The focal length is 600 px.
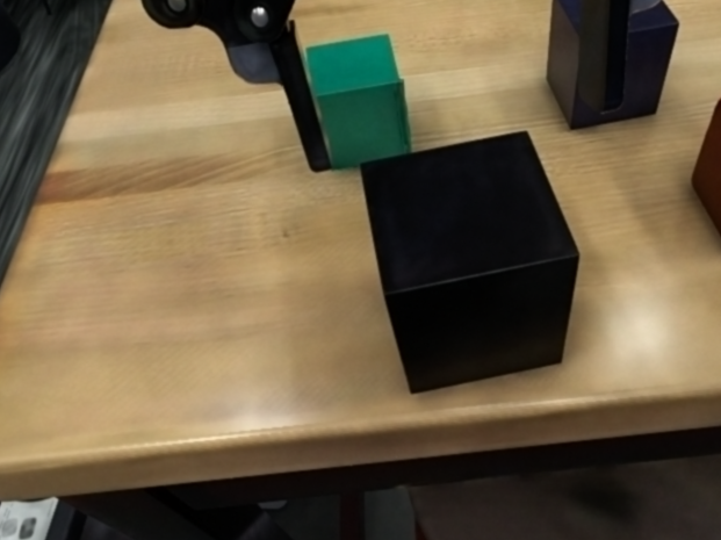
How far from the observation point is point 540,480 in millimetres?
505

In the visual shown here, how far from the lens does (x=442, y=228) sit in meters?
0.211

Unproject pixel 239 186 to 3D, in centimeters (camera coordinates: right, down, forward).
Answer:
(-6.2, -4.1, 35.2)

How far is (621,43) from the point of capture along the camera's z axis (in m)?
0.179

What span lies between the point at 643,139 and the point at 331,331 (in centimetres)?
19.7

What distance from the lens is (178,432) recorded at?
0.256m

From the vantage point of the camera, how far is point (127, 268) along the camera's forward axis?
0.325 meters

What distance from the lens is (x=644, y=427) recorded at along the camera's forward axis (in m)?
0.245

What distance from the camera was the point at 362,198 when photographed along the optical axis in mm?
330

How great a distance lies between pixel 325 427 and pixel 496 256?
0.102 m

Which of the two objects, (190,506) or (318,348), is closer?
(318,348)

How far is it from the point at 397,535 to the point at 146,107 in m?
0.999

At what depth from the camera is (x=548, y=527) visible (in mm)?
475

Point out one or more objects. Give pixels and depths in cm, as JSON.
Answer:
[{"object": "black block", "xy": [459, 322], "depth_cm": 21.2}]

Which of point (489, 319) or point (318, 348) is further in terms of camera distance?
point (318, 348)

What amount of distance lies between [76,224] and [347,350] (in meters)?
0.177

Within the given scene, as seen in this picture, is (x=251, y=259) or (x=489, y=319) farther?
(x=251, y=259)

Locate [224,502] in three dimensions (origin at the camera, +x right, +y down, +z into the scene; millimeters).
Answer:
(-76, 134, 339)
